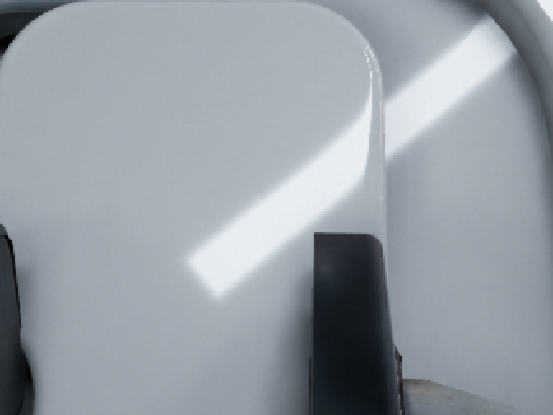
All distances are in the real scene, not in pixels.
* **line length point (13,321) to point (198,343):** 2.1 centimetres
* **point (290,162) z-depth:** 11.5 centimetres
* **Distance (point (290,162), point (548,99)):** 3.5 centimetres
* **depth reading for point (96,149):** 11.6 centimetres
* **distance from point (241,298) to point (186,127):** 2.2 centimetres
